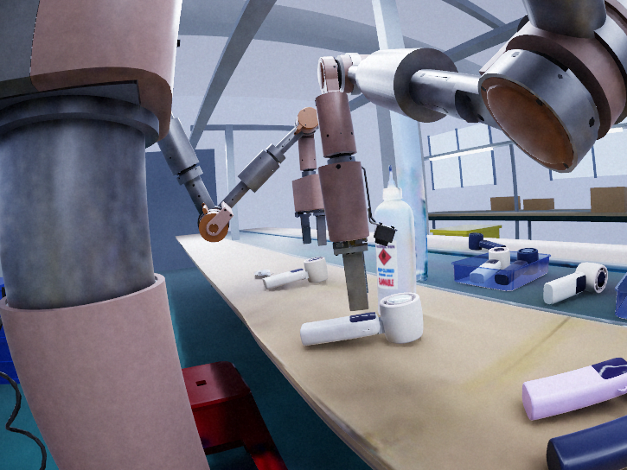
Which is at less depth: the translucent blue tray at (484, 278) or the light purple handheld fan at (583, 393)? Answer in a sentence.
Comparing the translucent blue tray at (484, 278) with the light purple handheld fan at (583, 393), the nearer to the camera is the light purple handheld fan.
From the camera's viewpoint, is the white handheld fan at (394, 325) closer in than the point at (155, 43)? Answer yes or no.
no
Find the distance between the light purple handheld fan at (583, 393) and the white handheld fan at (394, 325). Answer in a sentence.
The actual distance between the light purple handheld fan at (583, 393) and the white handheld fan at (394, 325) is close to 9.6 in.
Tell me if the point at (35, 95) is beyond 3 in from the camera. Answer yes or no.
yes
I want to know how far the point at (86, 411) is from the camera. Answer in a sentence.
The point at (86, 411) has a depth from the camera of 7.3 in.
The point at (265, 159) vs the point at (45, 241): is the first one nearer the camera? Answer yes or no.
no
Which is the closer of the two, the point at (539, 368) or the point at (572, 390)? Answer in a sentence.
Out of the point at (539, 368) and the point at (572, 390), closest to the camera is the point at (572, 390).
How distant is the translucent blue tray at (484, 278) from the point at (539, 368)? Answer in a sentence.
A straight line from the point at (539, 368) to the translucent blue tray at (484, 278) would be 14.3 in long.
